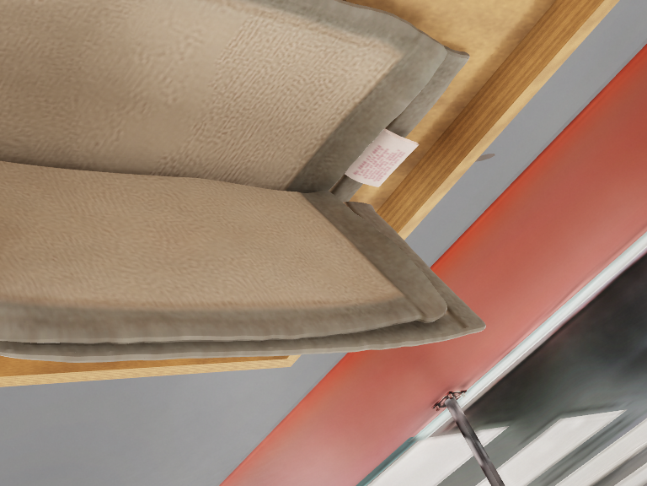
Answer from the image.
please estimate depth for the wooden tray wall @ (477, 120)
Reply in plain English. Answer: From the viewpoint of this photo, the wooden tray wall @ (477, 120) is 40.5cm away.
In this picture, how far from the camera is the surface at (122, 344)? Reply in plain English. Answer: The surface at (122, 344) appears at a camera distance of 25.0cm.
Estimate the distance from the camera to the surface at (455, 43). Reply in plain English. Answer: From the lens, the surface at (455, 43) is about 37.2cm away.
